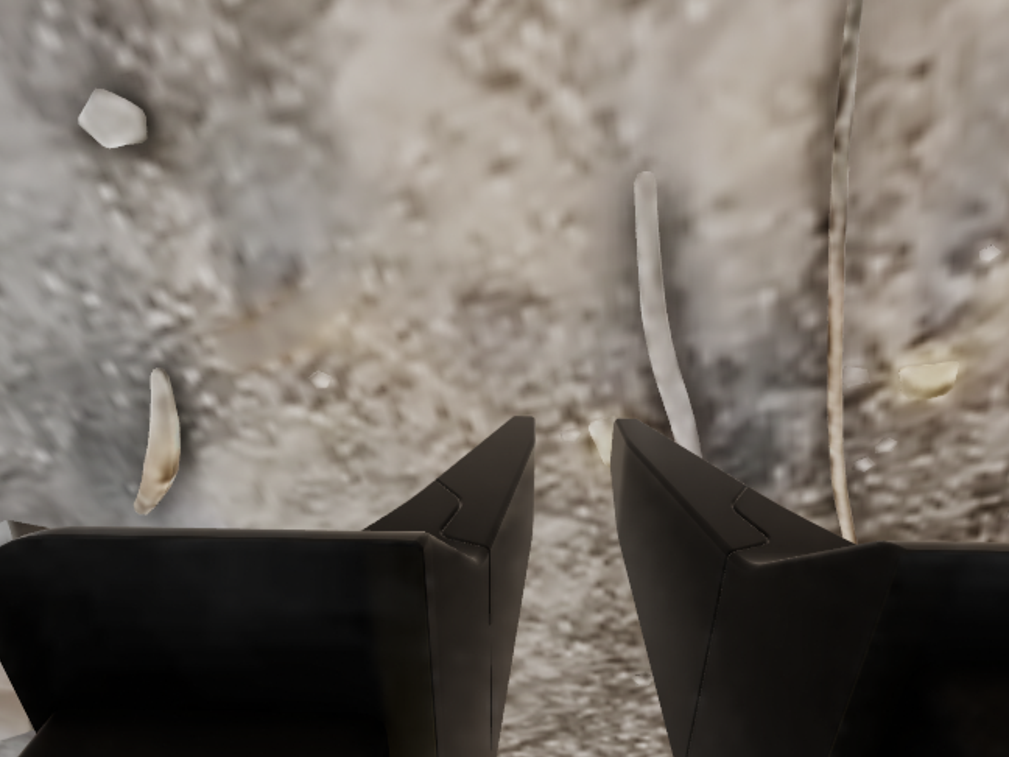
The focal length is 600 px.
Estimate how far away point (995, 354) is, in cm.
14.4
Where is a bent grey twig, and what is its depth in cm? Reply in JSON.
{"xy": [657, 334], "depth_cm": 14.1}
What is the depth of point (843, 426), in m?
0.155
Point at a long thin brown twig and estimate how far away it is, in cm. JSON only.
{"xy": [841, 207], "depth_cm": 12.9}
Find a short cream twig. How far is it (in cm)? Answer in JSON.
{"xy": [162, 455], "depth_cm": 16.4}
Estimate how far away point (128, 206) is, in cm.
14.1
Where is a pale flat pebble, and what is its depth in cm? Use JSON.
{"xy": [130, 125], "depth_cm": 12.8}
